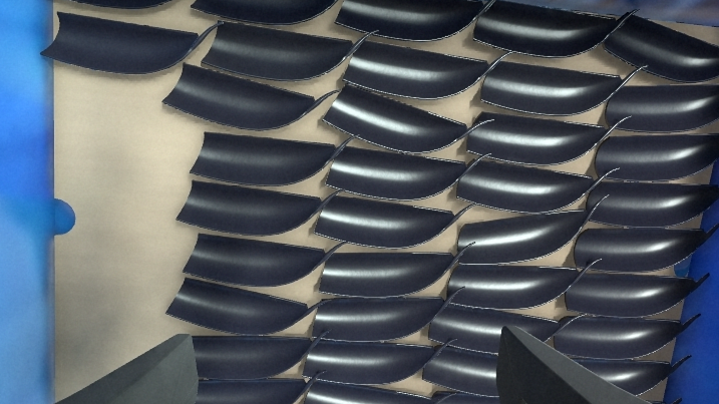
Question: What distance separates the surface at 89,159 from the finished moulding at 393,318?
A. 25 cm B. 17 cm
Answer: A. 25 cm

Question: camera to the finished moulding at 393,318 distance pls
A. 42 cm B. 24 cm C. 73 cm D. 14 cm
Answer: A. 42 cm

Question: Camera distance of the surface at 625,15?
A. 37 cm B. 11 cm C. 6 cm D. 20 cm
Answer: A. 37 cm

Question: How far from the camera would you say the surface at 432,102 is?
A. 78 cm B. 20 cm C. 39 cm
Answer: C. 39 cm

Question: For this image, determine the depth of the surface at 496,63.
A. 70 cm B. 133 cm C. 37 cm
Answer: C. 37 cm

